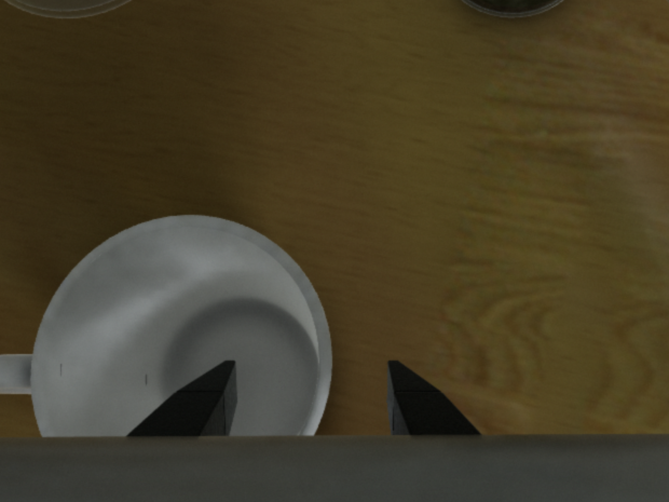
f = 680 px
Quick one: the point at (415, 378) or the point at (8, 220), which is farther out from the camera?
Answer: The point at (8, 220)
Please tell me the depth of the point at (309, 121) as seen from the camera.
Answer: Approx. 295 millimeters
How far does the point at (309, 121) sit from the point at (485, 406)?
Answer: Approx. 138 millimeters
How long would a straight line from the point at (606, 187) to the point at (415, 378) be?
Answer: Approx. 150 millimeters
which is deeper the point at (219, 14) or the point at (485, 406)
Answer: The point at (219, 14)
